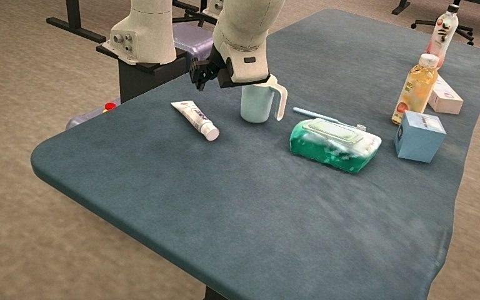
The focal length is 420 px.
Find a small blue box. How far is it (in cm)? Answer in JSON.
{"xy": [424, 130], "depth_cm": 88.7}
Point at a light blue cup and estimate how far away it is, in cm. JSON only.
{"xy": [258, 94], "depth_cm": 93.4}
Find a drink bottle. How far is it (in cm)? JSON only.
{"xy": [417, 84], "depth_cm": 98.6}
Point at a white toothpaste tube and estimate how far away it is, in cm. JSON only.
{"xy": [199, 118], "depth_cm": 91.6}
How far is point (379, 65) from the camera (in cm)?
138.5
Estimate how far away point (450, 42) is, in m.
1.677
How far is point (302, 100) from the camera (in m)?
1.114
